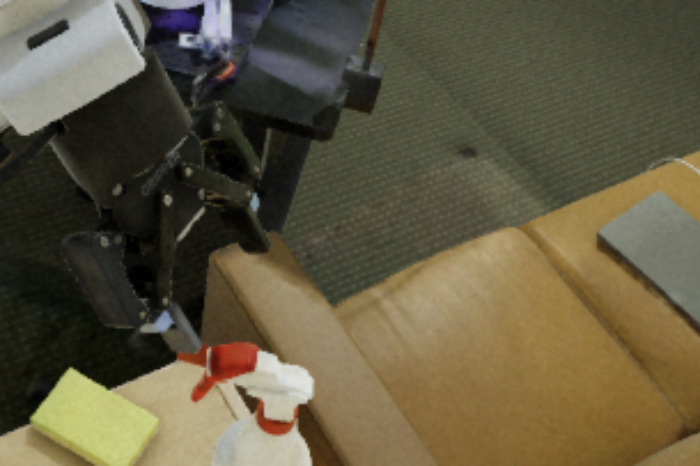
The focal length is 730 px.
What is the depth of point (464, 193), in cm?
210.4
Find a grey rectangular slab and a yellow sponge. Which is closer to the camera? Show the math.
Grey rectangular slab: pixel (655, 246), depth ≈ 139.7 cm
Yellow sponge: pixel (129, 430), depth ≈ 76.0 cm
Comparison: 76.0 < 139.7
Answer: yellow sponge
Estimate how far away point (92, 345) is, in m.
1.658
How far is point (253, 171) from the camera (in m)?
0.479
